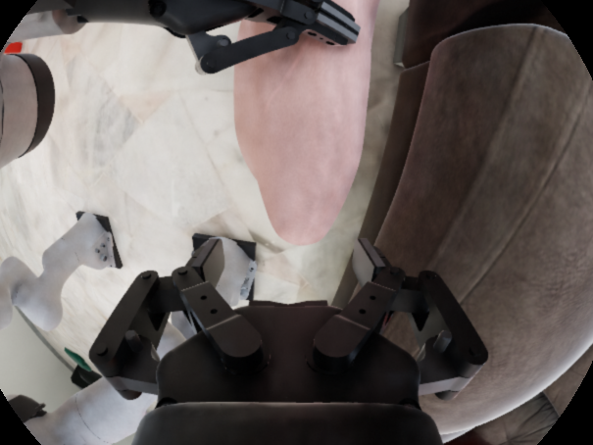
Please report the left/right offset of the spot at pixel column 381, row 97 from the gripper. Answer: Right by 19.0 centimeters.
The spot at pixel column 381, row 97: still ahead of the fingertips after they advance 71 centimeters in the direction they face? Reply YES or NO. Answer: NO.
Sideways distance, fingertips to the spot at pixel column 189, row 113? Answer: Left by 21.8 centimeters.
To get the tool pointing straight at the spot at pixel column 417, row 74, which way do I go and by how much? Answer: Right by 17.8 centimeters, then up by 17.6 centimeters.
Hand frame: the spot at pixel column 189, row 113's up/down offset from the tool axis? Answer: Up by 13.8 centimeters.
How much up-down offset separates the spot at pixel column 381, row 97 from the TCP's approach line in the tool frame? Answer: Up by 16.6 centimeters.
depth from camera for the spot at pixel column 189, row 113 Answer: Around 43.7 centimeters.
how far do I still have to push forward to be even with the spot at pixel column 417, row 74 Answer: Around 16.0 centimeters.
